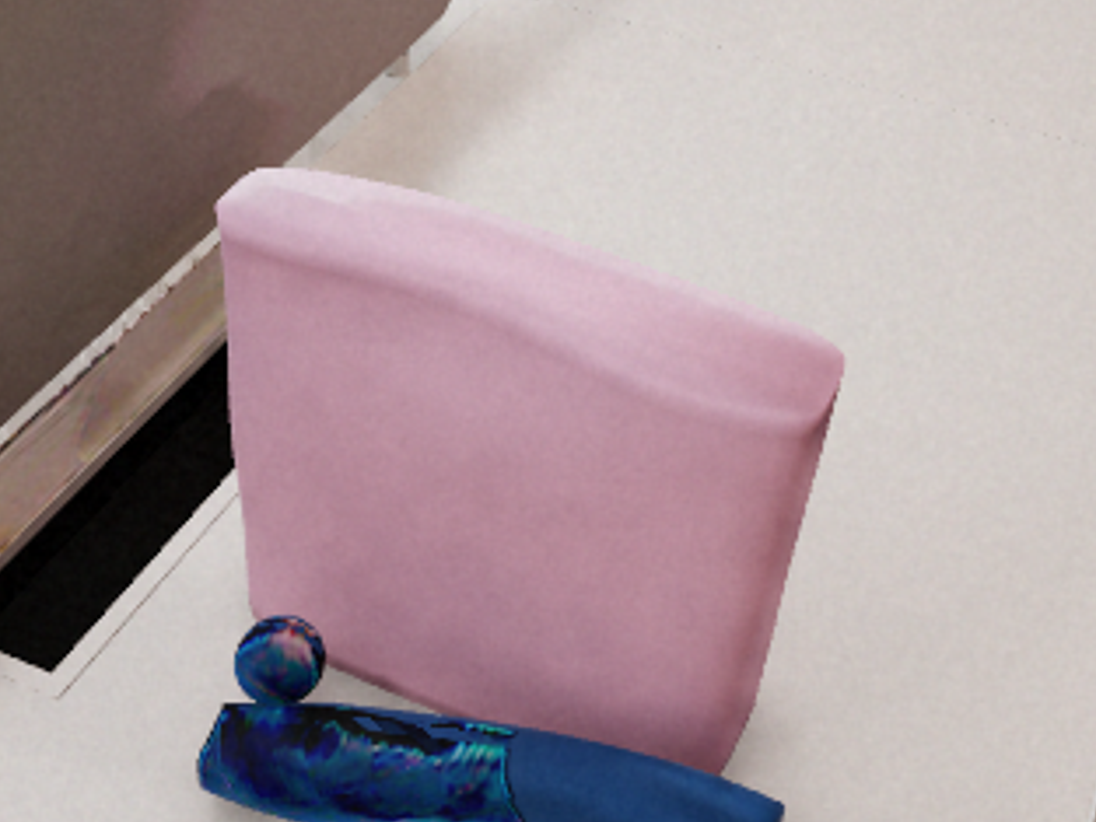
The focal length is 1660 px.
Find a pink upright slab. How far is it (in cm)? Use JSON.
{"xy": [488, 536], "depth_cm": 85.6}
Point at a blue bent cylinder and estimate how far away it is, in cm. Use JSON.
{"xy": [632, 802], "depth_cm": 84.9}
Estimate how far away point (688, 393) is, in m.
0.749
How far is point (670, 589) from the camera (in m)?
0.820
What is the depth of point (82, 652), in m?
0.963
